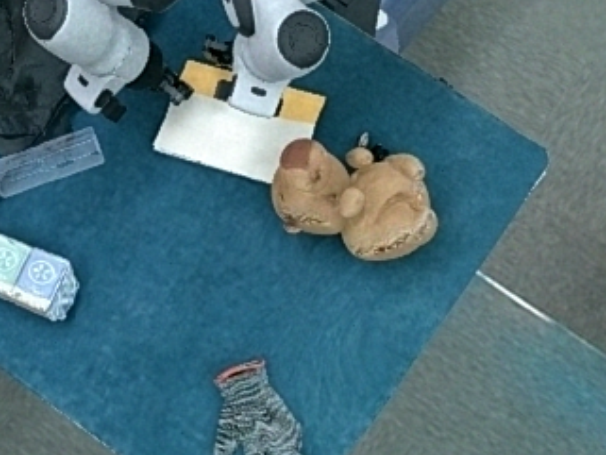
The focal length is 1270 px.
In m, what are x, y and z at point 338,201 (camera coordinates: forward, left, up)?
(1.738, -0.049, 0.036)

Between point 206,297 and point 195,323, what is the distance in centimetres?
4.1

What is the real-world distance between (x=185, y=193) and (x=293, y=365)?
298 mm

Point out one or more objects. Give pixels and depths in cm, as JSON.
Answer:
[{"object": "brown capybara plush", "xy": [304, 180], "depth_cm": 170.1}, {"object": "grey glove", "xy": [244, 408], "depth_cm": 173.7}]

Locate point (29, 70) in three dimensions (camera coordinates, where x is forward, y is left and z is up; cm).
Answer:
(183.9, 39.7, 22.7)

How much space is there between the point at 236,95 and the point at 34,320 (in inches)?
16.92

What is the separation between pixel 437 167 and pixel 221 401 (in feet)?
1.524

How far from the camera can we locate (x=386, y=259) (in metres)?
1.773

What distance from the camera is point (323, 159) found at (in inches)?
67.64

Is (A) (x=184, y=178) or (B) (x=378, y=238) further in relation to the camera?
(A) (x=184, y=178)

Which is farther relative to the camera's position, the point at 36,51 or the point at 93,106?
the point at 36,51

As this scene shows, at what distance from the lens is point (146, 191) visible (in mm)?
1842

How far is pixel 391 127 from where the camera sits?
6.174ft

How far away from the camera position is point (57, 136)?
1.852 meters

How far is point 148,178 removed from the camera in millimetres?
1849

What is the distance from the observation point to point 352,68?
75.20 inches

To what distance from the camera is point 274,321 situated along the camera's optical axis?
178.6 centimetres
